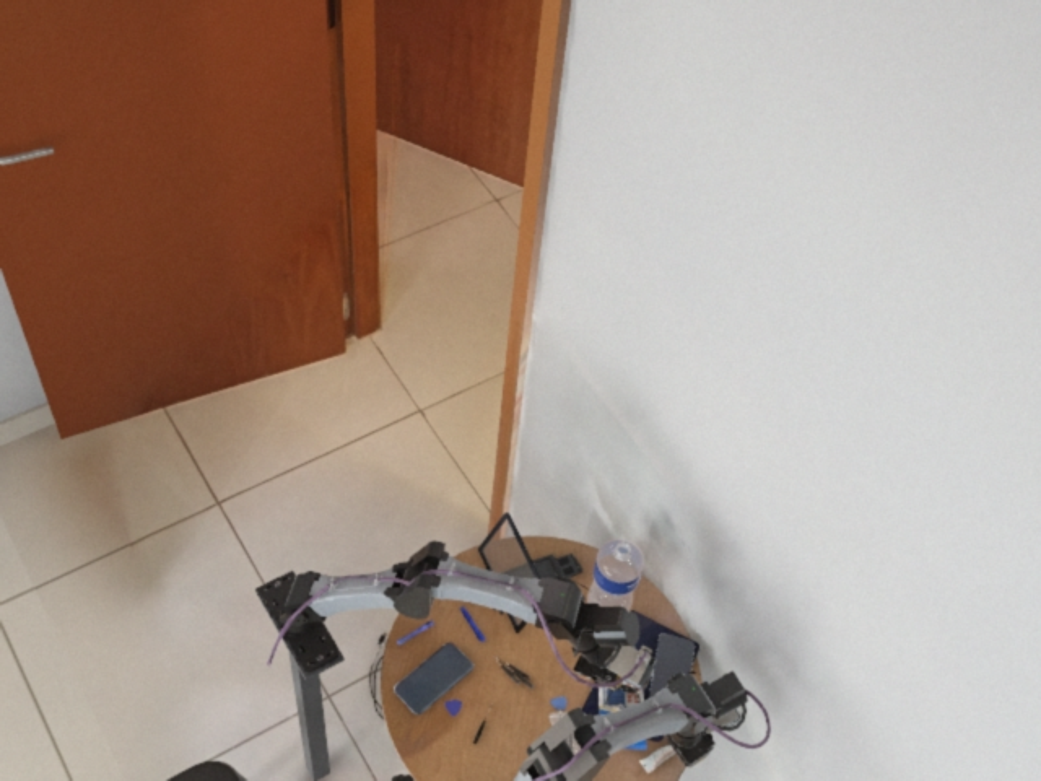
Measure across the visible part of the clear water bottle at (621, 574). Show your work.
Real size ~ 8.4 cm
Edges: (593, 567), (638, 579)
Size in the image = sqrt((638 - 593)**2 + (579 - 567)**2) = 47 px
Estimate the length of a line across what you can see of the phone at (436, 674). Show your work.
Real size ~ 14.5 cm
Edges: (404, 702), (463, 652)
Size in the image = sqrt((463 - 404)**2 + (702 - 652)**2) = 77 px
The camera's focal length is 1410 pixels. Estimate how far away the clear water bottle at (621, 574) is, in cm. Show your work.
Depth = focal length * real size / size in the image = 1410 * 8.4 / 47 = 252.0 cm
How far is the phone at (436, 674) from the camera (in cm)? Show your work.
Depth = focal length * real size / size in the image = 1410 * 14.5 / 77 = 265.5 cm
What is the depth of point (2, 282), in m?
3.32
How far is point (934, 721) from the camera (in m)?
2.08
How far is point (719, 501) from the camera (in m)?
2.39
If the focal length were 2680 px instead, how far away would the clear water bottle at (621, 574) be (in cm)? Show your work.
Depth = focal length * real size / size in the image = 2680 * 8.4 / 47 = 479.0 cm
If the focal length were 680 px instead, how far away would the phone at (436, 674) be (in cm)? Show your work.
Depth = focal length * real size / size in the image = 680 * 14.5 / 77 = 128.1 cm
